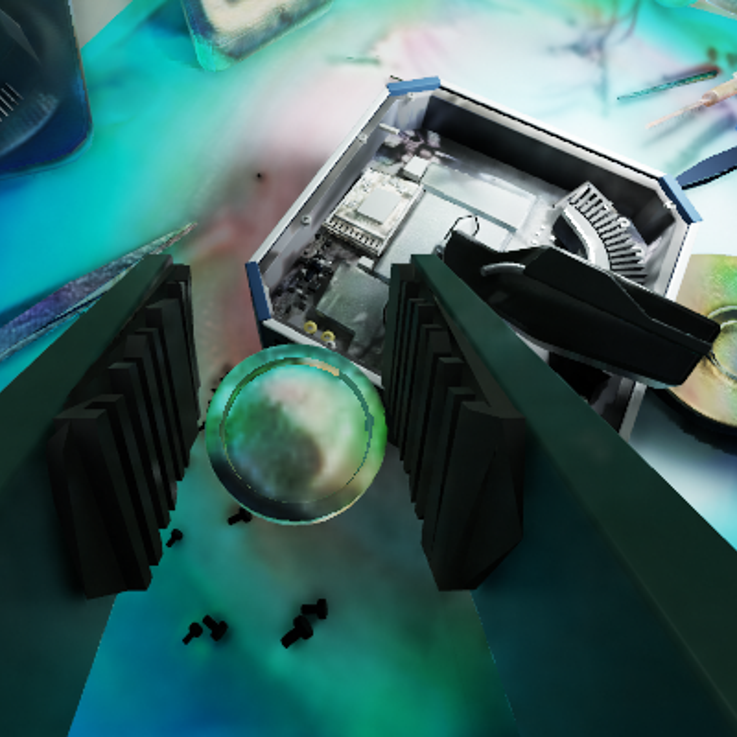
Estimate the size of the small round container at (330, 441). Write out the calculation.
Actual size ≈ 3.1 cm
Edges: (204, 434), (386, 434)
Apparent size = 386 - 204 = 182 px
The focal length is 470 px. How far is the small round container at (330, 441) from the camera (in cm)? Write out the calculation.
Depth = focal length * actual size / apparent size = 470 * 3.1 / 182 = 8.0 cm
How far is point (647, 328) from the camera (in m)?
0.114
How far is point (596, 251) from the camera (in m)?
0.167
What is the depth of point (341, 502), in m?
0.077
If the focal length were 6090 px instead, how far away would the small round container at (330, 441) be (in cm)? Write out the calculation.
Depth = focal length * actual size / apparent size = 6090 * 3.1 / 182 = 103.7 cm
